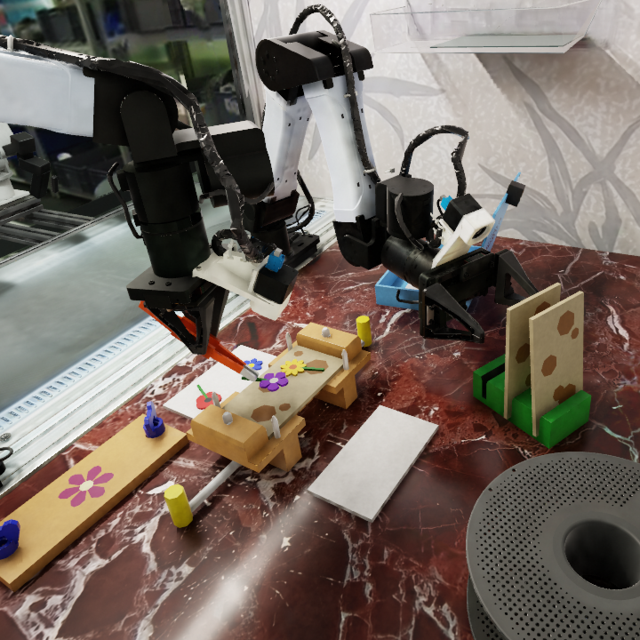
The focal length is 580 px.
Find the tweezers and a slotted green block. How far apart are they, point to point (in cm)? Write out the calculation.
Tweezers: at (244, 369), depth ~ 62.1 cm
Slotted green block: at (552, 434), depth ~ 59.7 cm
Difference in the image plane ~ 32.6 cm
Depth difference = 62.1 - 59.7 = 2.4 cm
Distance = sqrt(difference in the image plane**2 + depth difference**2) = sqrt(32.6**2 + 2.4**2) = 32.7 cm
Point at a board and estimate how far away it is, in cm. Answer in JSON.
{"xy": [117, 470], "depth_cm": 61.3}
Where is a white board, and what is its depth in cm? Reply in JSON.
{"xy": [359, 482], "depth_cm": 58.1}
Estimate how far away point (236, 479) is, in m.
0.60
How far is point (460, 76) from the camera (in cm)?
104.3
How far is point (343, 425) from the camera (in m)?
0.66
